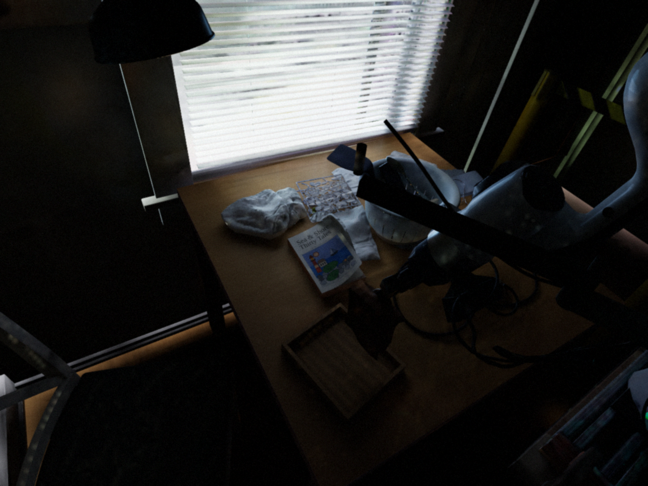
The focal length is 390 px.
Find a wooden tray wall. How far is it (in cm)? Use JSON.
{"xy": [367, 399], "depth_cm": 75.3}
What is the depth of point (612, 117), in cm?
132.0
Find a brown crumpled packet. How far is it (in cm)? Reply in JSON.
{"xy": [364, 309], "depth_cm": 75.6}
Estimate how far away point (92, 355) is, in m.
1.515
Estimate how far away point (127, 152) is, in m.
1.064
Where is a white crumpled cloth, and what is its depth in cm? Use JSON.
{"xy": [241, 218], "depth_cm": 105.5}
